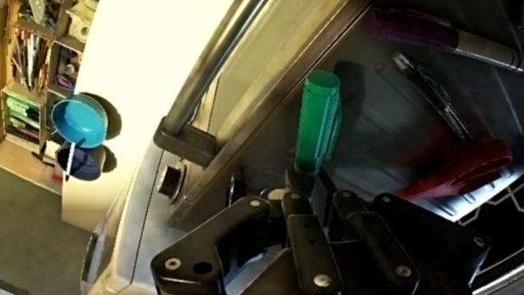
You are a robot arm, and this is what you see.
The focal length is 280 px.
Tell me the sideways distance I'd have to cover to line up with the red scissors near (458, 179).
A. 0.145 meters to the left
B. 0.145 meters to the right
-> B
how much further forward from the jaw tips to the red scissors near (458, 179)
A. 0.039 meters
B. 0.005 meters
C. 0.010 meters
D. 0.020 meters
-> D
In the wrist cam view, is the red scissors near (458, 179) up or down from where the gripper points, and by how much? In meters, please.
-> 0.012 meters down.
